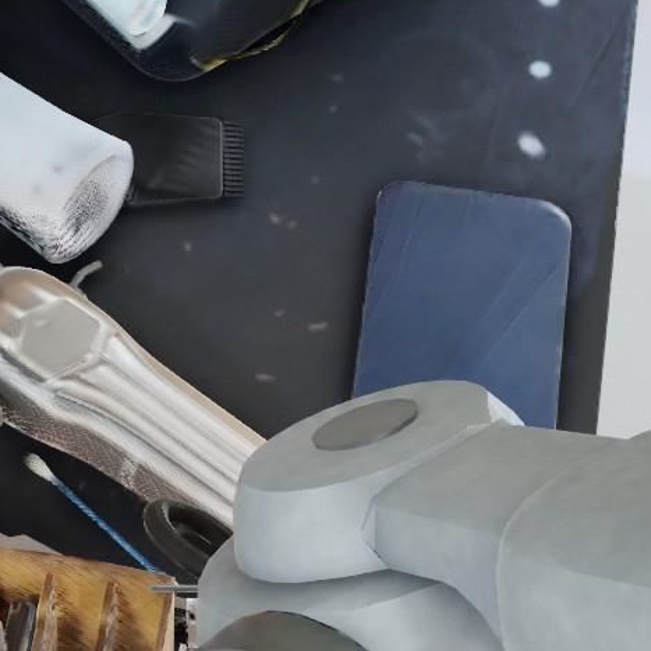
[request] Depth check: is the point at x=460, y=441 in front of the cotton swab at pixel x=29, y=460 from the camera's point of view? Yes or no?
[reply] yes
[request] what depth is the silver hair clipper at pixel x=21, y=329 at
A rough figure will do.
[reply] roughly 100 cm
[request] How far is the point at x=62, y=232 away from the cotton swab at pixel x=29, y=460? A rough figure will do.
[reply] roughly 9 cm
